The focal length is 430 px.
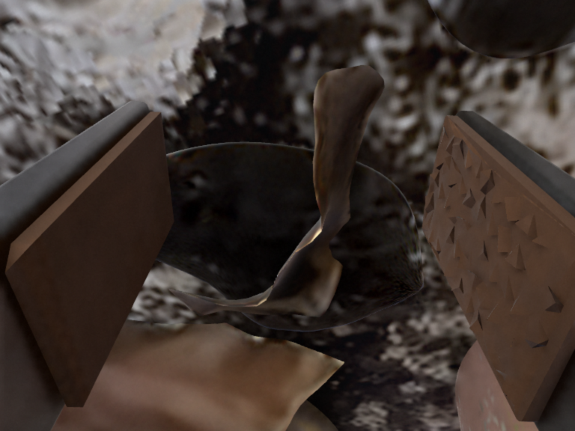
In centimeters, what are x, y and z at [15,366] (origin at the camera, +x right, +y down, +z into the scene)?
(-2.8, 1.5, 4.4)

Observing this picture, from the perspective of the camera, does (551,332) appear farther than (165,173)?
No

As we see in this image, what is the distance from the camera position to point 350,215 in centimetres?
10.7

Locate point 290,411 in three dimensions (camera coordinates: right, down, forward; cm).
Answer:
(0.1, 5.5, 12.0)

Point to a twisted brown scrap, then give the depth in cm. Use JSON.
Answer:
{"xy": [344, 108], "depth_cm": 8.6}

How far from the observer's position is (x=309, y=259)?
11.3cm

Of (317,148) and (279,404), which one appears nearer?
(317,148)

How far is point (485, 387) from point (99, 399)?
104mm

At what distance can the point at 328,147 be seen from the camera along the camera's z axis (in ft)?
0.281

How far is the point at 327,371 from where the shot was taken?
0.130 m

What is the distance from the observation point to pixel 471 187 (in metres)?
0.069

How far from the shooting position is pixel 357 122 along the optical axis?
0.090m

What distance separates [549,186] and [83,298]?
0.059m

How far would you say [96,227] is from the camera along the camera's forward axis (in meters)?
0.055

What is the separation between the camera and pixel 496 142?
67 millimetres

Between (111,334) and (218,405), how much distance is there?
0.068 meters

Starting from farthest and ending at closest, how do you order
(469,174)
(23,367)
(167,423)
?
(167,423), (469,174), (23,367)

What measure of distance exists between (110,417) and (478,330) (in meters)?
0.094
